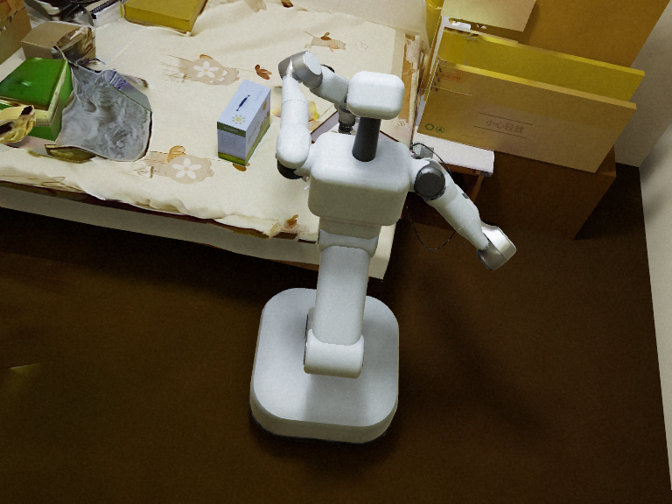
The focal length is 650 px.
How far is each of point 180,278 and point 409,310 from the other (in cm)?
106.4

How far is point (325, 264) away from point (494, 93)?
3.720ft

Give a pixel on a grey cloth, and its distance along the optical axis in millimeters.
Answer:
(103, 114), 2703 millimeters

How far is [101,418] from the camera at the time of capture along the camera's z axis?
2.580 metres

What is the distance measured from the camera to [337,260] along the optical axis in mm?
2173

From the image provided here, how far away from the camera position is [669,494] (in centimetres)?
265.8

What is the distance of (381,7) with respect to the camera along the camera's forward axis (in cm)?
325.1

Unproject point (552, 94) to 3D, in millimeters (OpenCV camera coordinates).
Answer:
(889, -648, 2669)

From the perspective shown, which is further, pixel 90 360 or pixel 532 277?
pixel 532 277

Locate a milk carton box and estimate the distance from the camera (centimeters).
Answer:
(247, 122), 255.1 centimeters

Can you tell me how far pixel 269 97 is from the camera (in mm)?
2699

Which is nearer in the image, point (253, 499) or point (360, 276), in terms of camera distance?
point (360, 276)

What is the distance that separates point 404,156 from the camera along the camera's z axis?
77.23 inches

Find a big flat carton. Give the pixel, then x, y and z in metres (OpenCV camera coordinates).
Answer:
(504,101), at (0.712, -0.634, 2.749)

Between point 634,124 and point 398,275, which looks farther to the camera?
point 634,124

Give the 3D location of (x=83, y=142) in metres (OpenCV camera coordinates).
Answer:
(-0.995, -0.433, 2.562)

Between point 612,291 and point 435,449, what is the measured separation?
4.160ft

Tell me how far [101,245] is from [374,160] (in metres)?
1.659

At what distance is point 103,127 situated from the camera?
2.638 metres

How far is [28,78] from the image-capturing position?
8.441 feet
